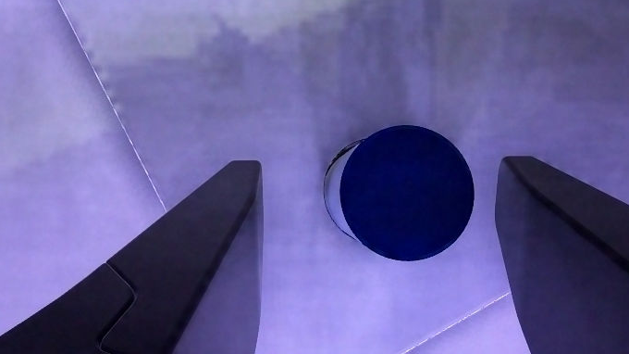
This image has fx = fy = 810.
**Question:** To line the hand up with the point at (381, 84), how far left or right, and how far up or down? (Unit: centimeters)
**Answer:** Right 0.3 cm, then up 0.6 cm.

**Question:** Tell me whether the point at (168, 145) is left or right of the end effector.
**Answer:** Left.

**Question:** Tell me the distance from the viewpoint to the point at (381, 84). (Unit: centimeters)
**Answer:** 13.2 cm.

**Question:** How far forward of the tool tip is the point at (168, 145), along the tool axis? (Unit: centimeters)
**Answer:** 2.1 cm.

